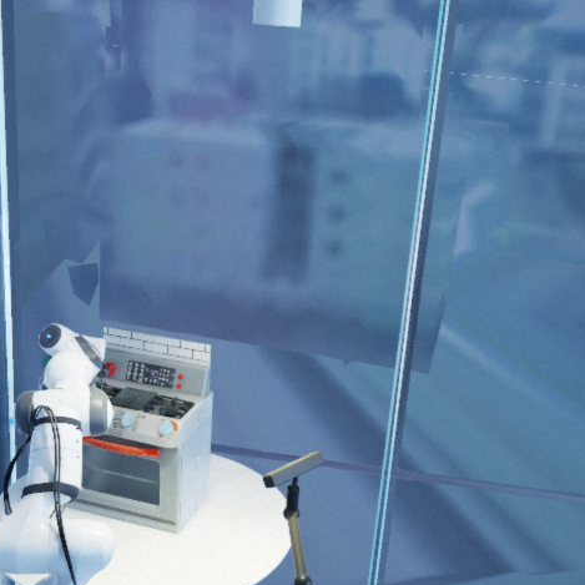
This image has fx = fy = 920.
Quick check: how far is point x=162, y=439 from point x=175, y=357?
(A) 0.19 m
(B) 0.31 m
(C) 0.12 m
B
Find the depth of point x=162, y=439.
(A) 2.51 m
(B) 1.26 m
A
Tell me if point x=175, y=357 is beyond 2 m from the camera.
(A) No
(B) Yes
B
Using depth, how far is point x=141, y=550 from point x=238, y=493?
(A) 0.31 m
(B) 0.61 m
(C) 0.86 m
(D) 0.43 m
D
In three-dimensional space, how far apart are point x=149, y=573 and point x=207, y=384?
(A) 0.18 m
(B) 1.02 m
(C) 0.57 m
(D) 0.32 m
C
